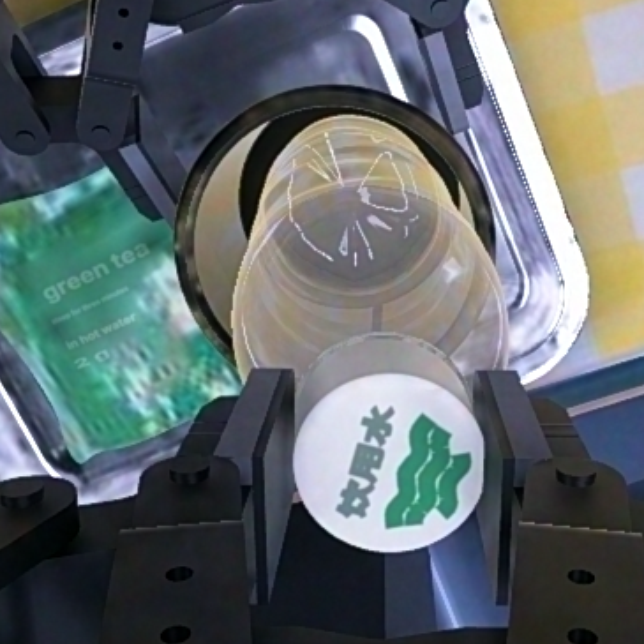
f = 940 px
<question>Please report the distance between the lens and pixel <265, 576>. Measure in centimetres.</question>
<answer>Estimated at 12.8 centimetres.</answer>
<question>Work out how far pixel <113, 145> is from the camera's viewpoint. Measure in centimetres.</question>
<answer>It's roughly 25.7 centimetres from the lens.</answer>
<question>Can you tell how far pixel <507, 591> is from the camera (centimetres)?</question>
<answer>Pixel <507, 591> sits about 12.6 centimetres away.</answer>
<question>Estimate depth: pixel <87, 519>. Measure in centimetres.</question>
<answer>Maybe 11.6 centimetres.</answer>
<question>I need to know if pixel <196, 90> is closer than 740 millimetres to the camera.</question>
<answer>yes</answer>
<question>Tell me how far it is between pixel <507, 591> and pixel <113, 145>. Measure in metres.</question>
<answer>The distance is about 0.175 metres.</answer>
